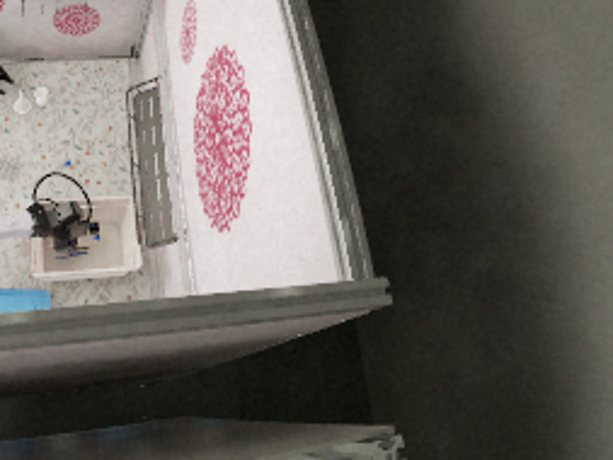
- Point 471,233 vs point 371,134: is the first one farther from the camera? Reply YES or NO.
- NO
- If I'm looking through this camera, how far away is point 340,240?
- Somewhere near 56 cm.
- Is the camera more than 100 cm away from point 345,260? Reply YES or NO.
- NO
